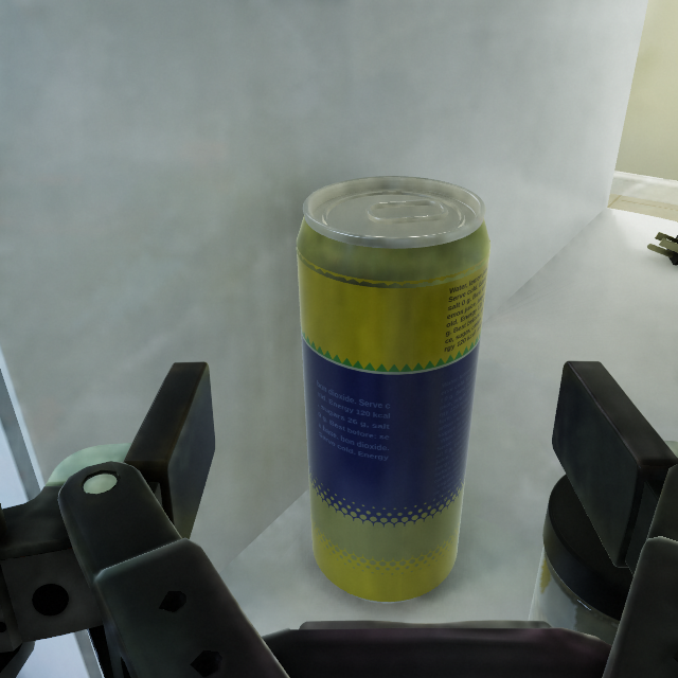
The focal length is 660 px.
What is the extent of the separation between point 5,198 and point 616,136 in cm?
53.1

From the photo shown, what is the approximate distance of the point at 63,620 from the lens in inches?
3.75

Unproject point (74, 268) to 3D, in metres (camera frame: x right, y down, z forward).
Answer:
(-0.067, -0.018, 0.167)

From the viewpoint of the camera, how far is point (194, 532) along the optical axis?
24.0 centimetres

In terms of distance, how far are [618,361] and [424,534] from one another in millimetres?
214

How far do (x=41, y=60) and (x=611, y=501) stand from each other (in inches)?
5.74

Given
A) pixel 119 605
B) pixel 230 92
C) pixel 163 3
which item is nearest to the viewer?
pixel 119 605

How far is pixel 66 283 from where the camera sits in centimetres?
16.7

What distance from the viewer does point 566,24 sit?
39.2 cm

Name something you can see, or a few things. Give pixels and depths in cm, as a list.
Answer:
- black power cable (665, 241): 49.0 cm

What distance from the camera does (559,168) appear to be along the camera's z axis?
1.513 ft

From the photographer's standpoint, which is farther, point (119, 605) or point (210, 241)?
point (210, 241)

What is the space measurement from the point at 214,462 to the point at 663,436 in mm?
222

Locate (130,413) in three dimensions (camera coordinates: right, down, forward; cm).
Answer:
(-6.2, 2.2, 19.8)

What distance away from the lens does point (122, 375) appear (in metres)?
0.19

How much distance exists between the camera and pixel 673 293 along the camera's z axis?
45.5cm

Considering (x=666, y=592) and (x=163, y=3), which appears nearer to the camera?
(x=666, y=592)

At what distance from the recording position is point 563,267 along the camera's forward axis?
0.49 m
